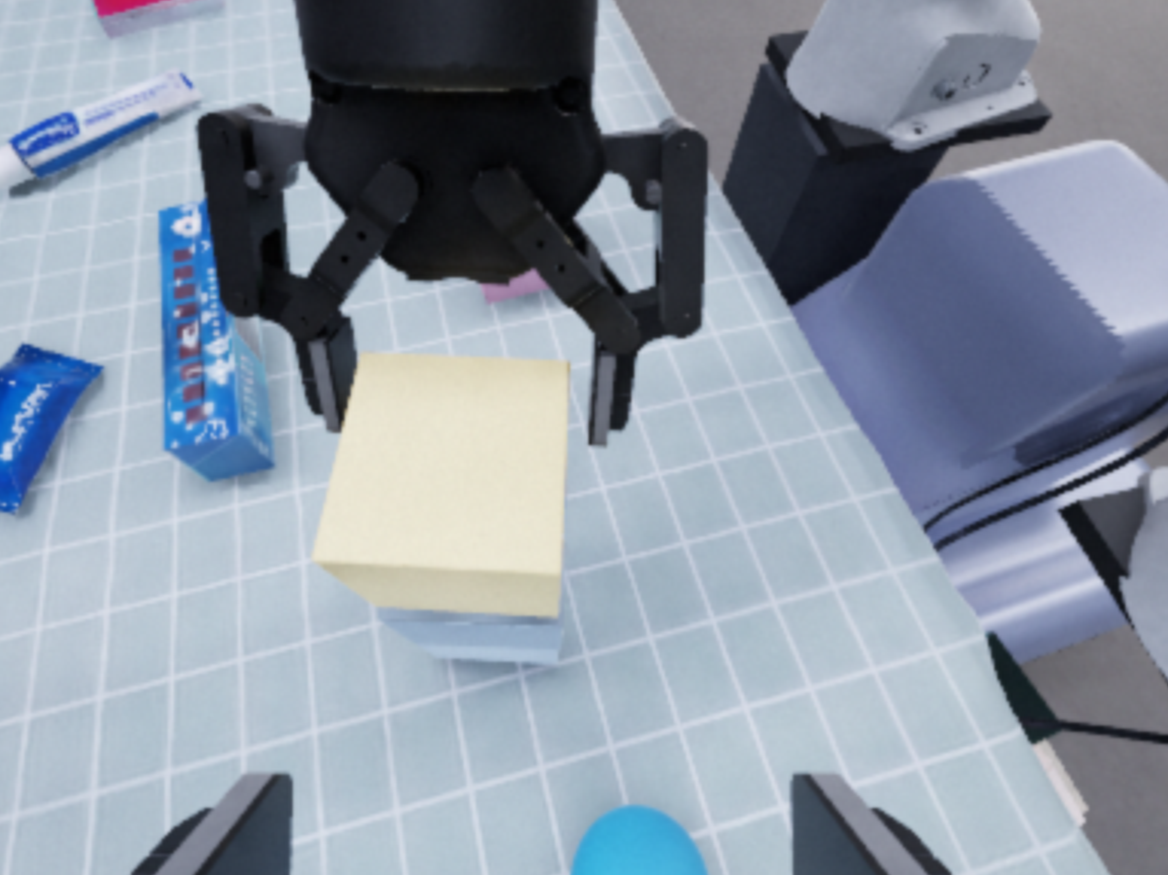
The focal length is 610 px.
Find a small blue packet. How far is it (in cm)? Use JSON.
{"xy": [25, 437], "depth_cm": 39.4}
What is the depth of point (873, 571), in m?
0.373
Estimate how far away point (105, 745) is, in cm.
33.2
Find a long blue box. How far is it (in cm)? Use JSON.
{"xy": [196, 373], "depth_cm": 38.2}
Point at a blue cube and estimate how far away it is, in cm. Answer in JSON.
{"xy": [477, 623], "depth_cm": 22.8}
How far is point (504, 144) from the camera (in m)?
0.160
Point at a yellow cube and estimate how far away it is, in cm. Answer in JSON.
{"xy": [434, 507], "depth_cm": 17.6}
